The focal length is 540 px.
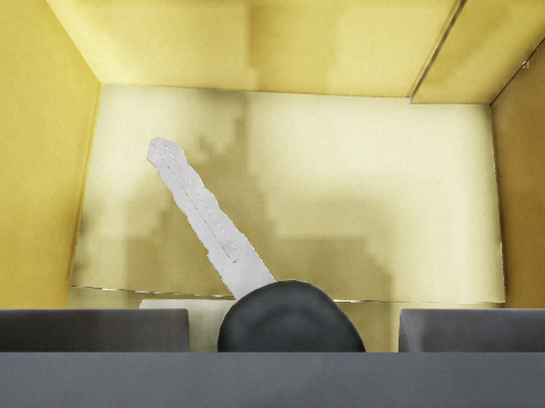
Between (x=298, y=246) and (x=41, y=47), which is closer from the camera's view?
(x=41, y=47)

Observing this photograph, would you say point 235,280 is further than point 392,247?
No

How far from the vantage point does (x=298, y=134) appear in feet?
0.59

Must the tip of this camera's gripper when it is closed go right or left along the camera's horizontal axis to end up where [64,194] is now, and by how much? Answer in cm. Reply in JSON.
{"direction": "left", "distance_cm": 6.6}

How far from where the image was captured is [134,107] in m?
0.18

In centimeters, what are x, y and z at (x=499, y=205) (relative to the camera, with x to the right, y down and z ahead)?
(7.3, 0.1, 17.4)

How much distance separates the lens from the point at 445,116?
0.18 m

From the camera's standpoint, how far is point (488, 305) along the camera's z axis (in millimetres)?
166

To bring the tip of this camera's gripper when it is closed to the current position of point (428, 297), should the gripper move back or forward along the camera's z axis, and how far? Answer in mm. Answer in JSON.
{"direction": "forward", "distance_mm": 61}

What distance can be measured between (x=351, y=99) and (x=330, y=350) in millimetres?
105

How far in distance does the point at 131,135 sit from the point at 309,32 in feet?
0.23

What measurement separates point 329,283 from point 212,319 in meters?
0.07

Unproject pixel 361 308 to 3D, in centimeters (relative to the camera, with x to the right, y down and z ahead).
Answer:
(2.7, 3.2, 16.7)

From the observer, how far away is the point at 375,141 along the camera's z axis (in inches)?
7.05

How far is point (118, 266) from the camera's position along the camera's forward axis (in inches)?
6.65

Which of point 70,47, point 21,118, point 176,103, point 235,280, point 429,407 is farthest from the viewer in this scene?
point 176,103

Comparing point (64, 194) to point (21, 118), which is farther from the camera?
point (64, 194)

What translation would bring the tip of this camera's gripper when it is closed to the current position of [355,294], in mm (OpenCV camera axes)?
(21, 1, 62)

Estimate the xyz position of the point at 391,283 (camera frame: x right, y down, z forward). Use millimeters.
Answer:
(36, 25, 166)

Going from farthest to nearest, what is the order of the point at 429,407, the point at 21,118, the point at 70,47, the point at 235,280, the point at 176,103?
the point at 176,103, the point at 70,47, the point at 21,118, the point at 235,280, the point at 429,407

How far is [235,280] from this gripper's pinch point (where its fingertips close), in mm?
16

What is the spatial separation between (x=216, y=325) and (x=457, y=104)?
4.77 inches

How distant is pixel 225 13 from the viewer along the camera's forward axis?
0.14 m

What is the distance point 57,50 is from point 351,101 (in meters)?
0.09

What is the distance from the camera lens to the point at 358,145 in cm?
17.9

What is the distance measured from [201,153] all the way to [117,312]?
0.12m

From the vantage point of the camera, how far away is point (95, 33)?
0.518ft
